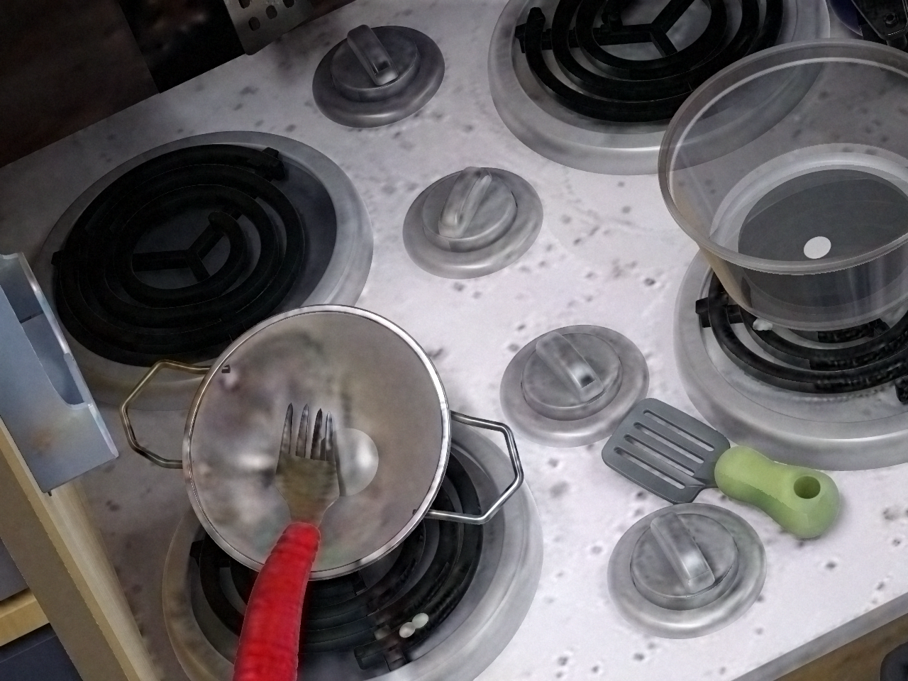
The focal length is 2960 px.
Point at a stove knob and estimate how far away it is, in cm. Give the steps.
Position in the image: (473, 194)
Opposite edges: (426, 235), (509, 188)
Apparent size = √((509 − 426)² + (235 − 188)²) = 95 px
True size ≈ 3.6 cm
Depth = focal length × true size ÷ apparent size = 2960 × 3.6 ÷ 95 = 112.2 cm
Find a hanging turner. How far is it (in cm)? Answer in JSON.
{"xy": [264, 32], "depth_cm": 114.0}
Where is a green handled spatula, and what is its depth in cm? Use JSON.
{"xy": [762, 477], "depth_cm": 100.5}
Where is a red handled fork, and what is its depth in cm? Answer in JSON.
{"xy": [264, 650], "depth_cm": 97.1}
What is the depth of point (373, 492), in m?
1.03
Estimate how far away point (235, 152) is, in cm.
116.6
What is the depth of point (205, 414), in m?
1.03
